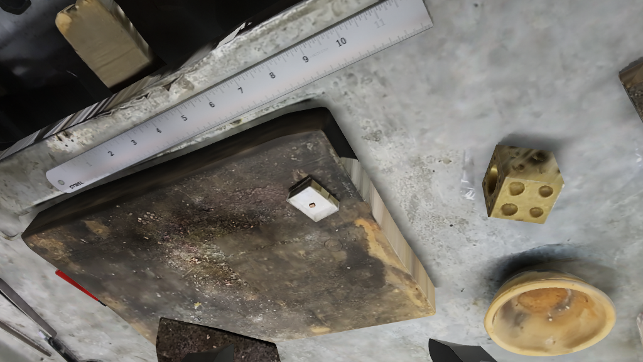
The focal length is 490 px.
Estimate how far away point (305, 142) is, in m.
0.315
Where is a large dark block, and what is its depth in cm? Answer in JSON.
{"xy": [248, 268], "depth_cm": 40.8}
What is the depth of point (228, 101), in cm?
33.3
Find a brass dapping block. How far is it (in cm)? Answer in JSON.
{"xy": [525, 185], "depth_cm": 30.8}
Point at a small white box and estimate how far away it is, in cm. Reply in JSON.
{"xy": [295, 197], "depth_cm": 33.5}
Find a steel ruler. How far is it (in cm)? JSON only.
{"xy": [304, 56], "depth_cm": 30.4}
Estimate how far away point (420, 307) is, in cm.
41.1
